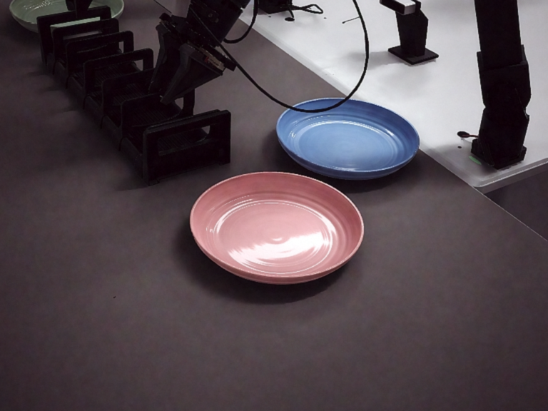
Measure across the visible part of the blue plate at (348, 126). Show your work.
True size ≈ 19.7 cm
Edges: (277, 139), (419, 139)
Apparent size = 419 - 277 = 142 px
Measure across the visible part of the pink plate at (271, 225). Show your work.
True size ≈ 19.9 cm
Edges: (190, 228), (363, 228)
Apparent size = 363 - 190 = 173 px
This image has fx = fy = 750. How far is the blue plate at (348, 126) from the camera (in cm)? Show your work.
Distance from the camera = focal length × true size / apparent size = 750 × 19.7 / 142 = 104.0 cm
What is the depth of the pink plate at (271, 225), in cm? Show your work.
Distance from the camera = focal length × true size / apparent size = 750 × 19.9 / 173 = 86.3 cm
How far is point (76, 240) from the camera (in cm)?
84.9
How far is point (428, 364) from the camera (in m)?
0.728
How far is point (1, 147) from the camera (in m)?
0.995
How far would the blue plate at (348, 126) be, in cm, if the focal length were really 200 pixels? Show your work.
Distance from the camera = focal length × true size / apparent size = 200 × 19.7 / 142 = 27.7 cm
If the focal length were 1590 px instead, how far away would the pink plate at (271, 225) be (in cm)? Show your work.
Distance from the camera = focal length × true size / apparent size = 1590 × 19.9 / 173 = 182.9 cm
